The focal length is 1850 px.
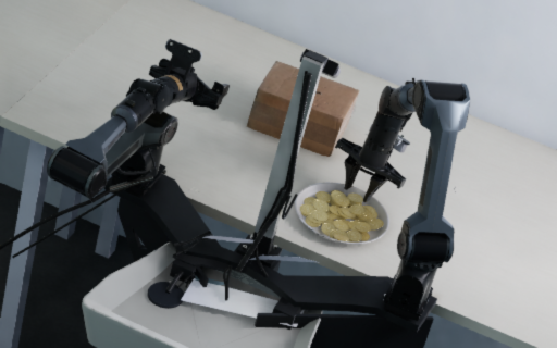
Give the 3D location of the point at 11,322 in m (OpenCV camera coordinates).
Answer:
(-0.613, 0.341, 4.255)

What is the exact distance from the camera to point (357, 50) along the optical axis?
4288 mm

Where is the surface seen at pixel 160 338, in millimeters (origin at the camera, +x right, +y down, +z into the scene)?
(-215, 300, 3369)

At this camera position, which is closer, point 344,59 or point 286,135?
point 286,135

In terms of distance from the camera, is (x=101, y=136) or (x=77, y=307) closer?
(x=101, y=136)

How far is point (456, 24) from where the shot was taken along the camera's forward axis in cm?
415.6

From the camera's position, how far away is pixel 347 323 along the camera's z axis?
3585 millimetres

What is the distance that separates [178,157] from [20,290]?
57.2cm

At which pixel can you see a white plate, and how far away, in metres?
(300, 198), 3.841 metres

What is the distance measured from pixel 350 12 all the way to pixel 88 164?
1.04m

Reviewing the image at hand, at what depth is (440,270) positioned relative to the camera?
3.77 metres

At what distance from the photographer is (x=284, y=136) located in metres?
3.48

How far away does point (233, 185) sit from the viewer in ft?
12.62

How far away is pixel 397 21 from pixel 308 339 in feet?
3.29

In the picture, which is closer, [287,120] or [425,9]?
[287,120]

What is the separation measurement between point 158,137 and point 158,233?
8.30 inches

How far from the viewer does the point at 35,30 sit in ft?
13.60

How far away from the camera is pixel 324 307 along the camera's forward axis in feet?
11.73
